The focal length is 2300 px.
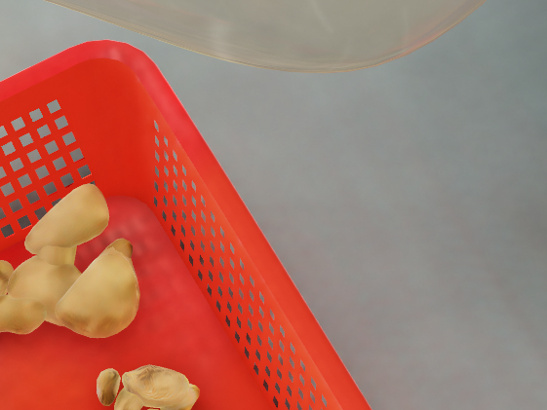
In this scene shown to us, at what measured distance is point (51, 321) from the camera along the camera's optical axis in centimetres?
117.0

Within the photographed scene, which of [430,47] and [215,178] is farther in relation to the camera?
[430,47]

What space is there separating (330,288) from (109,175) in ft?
0.438

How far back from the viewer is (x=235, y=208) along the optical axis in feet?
3.599

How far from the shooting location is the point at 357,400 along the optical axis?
1.040 m

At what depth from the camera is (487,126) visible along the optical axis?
3.982 feet

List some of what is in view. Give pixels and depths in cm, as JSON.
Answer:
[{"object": "red plastic basket", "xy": [47, 392], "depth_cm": 117.0}, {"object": "ginger root", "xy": [108, 294], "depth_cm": 113.2}]

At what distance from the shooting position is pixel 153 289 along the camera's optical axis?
1.193m

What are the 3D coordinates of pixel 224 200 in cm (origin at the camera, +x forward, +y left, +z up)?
(110.0, 2.3, 0.2)

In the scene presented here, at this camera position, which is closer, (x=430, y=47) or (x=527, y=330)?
(x=527, y=330)

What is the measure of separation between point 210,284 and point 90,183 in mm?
106

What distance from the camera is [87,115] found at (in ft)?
3.875

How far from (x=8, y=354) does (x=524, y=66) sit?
31.2 centimetres

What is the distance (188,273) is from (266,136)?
9.1cm

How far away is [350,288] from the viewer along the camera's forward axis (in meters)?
1.179

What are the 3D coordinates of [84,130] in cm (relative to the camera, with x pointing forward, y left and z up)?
(118.8, 9.8, 3.8)

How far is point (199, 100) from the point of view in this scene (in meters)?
1.250
